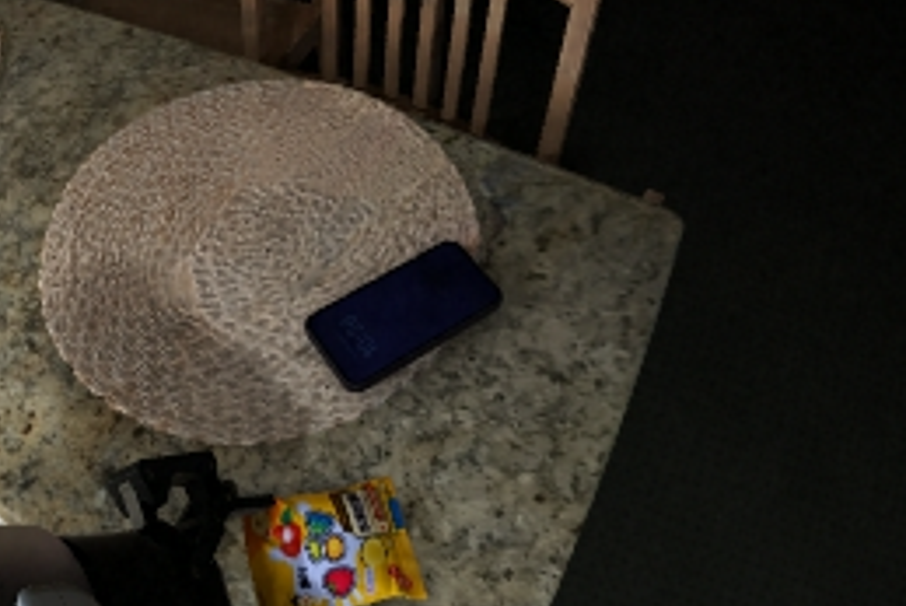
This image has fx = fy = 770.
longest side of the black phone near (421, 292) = 144 millimeters
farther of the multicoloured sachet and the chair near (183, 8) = The chair
